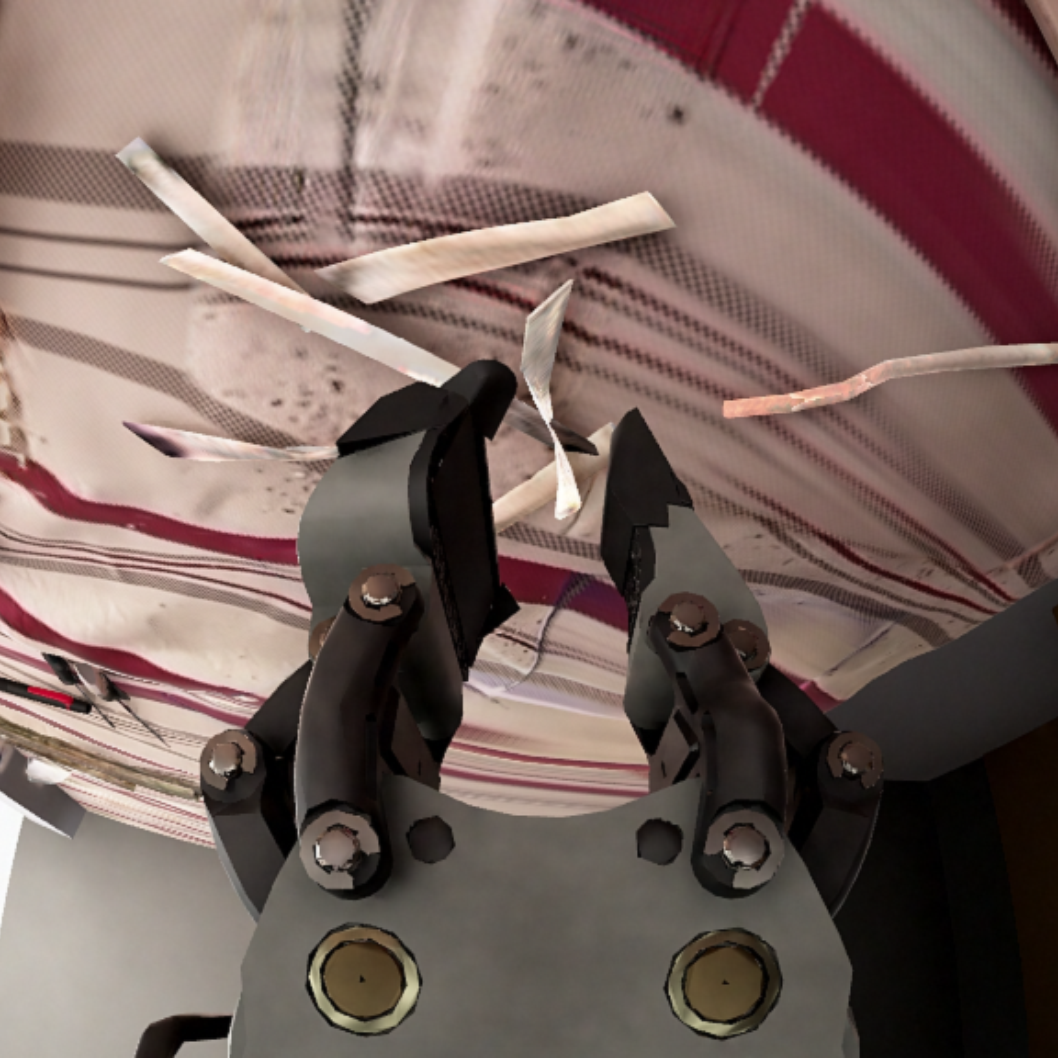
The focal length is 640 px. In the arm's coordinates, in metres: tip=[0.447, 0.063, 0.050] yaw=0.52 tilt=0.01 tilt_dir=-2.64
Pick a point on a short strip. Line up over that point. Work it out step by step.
Short strip: pixel (544, 344)
Where the gripper would land: (559, 340)
Offset right in the image ~ -0.003 m
Offset up in the image ~ 0.002 m
Image right, in the arm's axes = (cos(yaw), sin(yaw)) = (cos(0.52), sin(0.52)) = (0.868, 0.497)
Image up, in the arm's axes = (-sin(yaw), cos(yaw)) = (-0.497, 0.868)
Move = offset right * image right + offset up * image up = -0.003 * (0.868, 0.497) + 0.002 * (-0.497, 0.868) = (-0.004, 0.000) m
New position = tip + move = (0.447, 0.063) + (-0.004, 0.000) = (0.443, 0.063) m
Distance to move = sqrt((-0.004)**2 + 0.000**2) = 0.004 m
Lined up before the move (within 0.02 m)? 0.004 < 0.02, so yes
